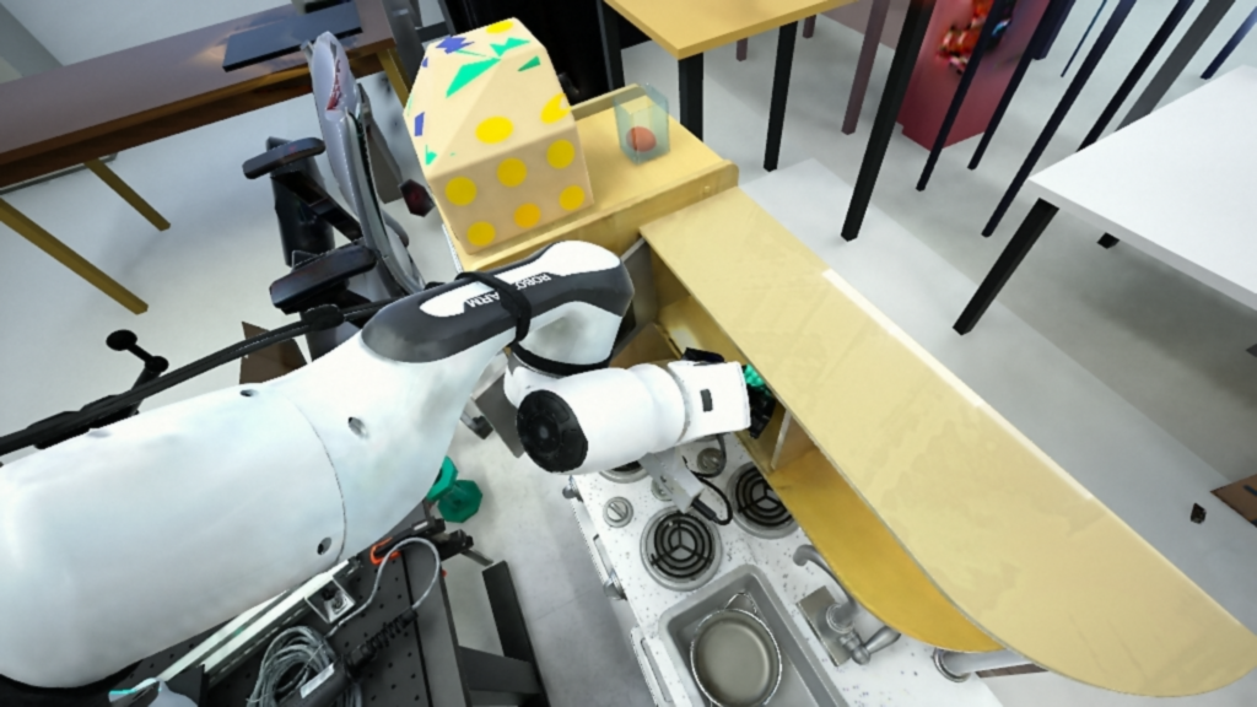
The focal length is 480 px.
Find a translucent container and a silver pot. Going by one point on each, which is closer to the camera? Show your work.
Translucent container: at (647, 135), depth ~ 66.0 cm
Silver pot: at (749, 675), depth ~ 73.9 cm
Compare the depths: 66.0 < 73.9
Closer to the camera: translucent container
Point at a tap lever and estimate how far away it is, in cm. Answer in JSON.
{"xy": [858, 657], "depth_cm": 64.2}
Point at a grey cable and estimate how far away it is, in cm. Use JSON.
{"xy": [317, 651], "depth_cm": 61.0}
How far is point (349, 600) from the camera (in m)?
0.659
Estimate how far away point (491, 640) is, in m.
1.260
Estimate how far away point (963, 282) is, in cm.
175.8
